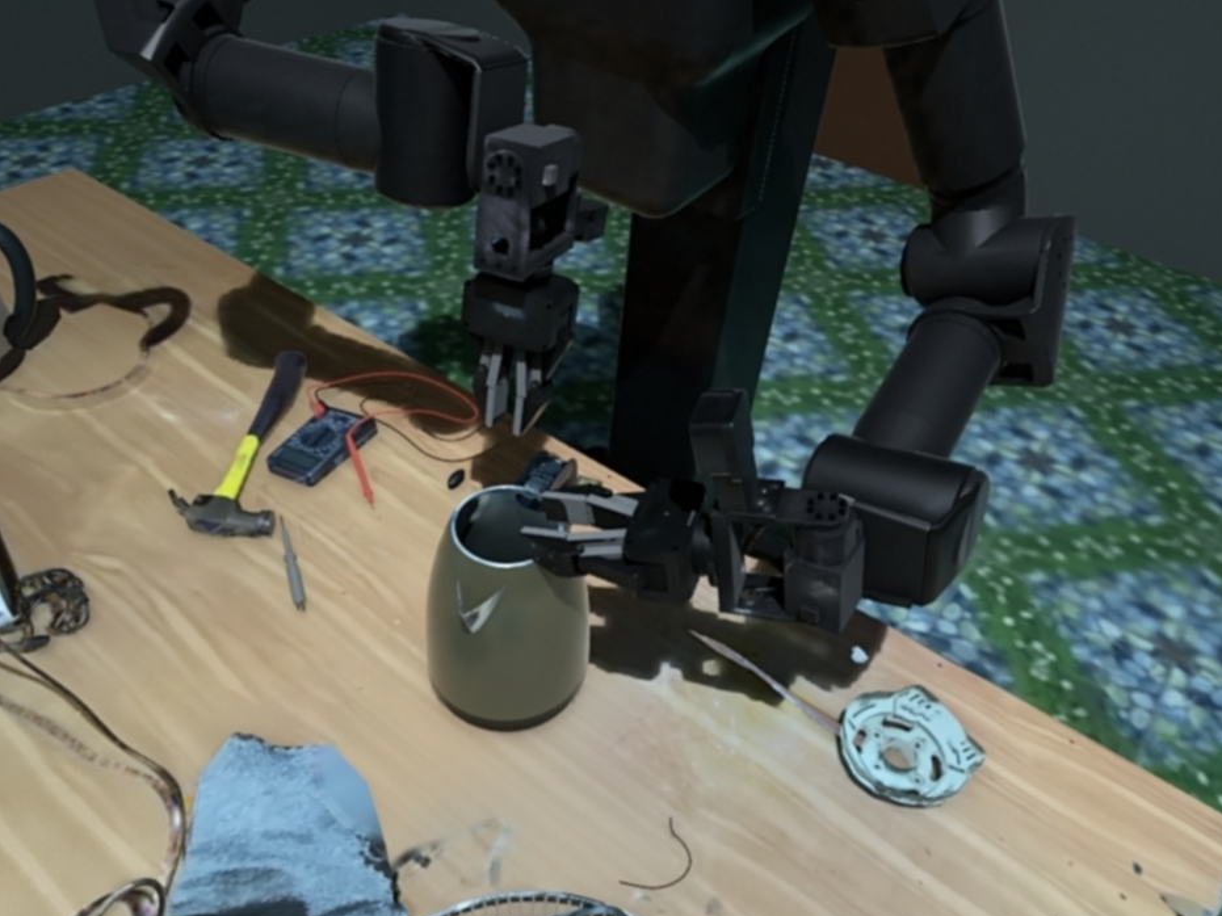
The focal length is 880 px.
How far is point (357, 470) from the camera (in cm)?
101.0
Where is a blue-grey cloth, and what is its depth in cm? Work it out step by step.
Position in the image: (316, 860)
Edges: (189, 833), (392, 885)
Size in the image = √((392 - 189)² + (885 - 833)²) = 210 px
Physical size ≈ 17.3 cm
Distance from the camera = focal length × physical size / size in the image = 880 × 17.3 / 210 = 72.5 cm
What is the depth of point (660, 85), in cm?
74.2
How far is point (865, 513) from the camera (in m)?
0.604
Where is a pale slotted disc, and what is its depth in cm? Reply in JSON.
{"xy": [928, 723], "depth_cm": 80.8}
